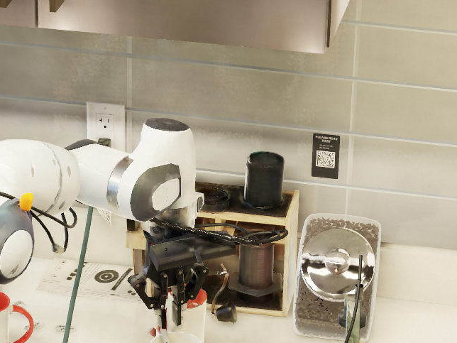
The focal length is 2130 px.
The black container at x=266, y=171 — how wide is it in reality?
Answer:
Approx. 0.2 ft.
The black container at x=266, y=171: how long?
Answer:
Approx. 0.4 ft.
